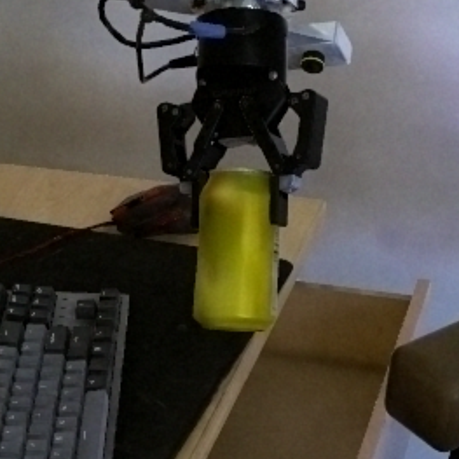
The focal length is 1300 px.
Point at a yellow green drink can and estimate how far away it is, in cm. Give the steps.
Location: (246, 262)
Opposite edges: (234, 331), (240, 167)
Size in the image = √((240 − 234)² + (331 − 167)²) = 164 px
Actual size ≈ 12.8 cm
Distance = focal length × actual size / size in the image = 1300 × 12.8 / 164 = 101.5 cm
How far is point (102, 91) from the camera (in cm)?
174.9
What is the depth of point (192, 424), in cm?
102.7
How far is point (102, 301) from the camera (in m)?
1.134
